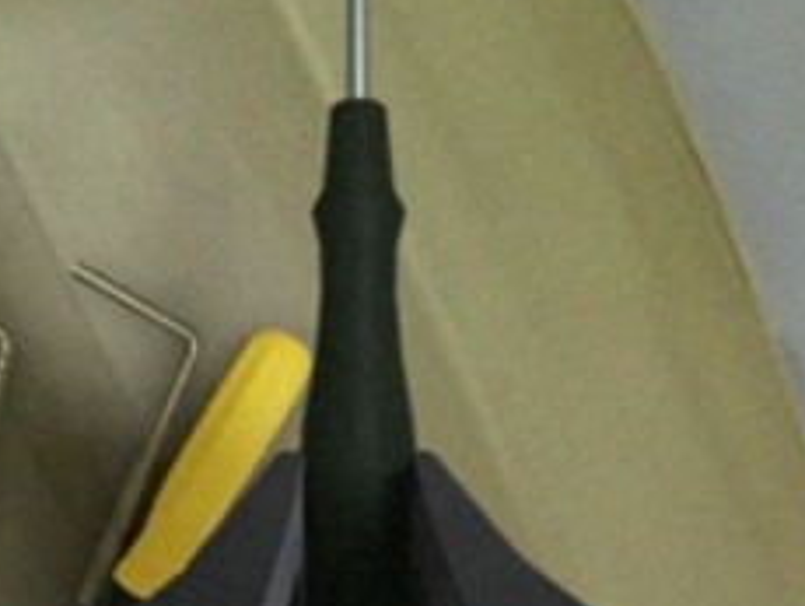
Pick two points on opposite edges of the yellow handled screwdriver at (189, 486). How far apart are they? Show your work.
Real size: about 1.7 cm
Edge pixels: (168, 474), (227, 509)
Size in the image = sqrt((227 - 168)^2 + (509 - 474)^2) = 69 px
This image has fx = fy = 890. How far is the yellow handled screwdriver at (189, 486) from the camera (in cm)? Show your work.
Depth = focal length * real size / size in the image = 890 * 1.7 / 69 = 21.9 cm
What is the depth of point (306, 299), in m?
0.24
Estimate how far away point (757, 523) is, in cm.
28.7
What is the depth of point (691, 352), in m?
0.28
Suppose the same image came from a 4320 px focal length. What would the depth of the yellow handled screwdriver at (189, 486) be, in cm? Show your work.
Depth = focal length * real size / size in the image = 4320 * 1.7 / 69 = 106.4 cm
